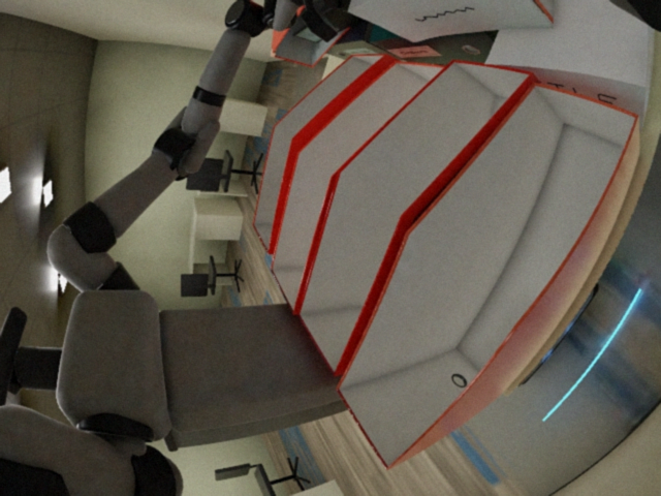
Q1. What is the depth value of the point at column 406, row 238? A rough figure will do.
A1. Roughly 23 cm.

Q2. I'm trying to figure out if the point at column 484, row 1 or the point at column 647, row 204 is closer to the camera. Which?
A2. The closer one is the point at column 484, row 1.

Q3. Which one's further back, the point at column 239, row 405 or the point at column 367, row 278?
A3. The point at column 367, row 278 is the more distant one.

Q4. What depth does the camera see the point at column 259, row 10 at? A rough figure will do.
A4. That's 36 cm.

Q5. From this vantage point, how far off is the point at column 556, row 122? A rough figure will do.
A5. Close to 26 cm.

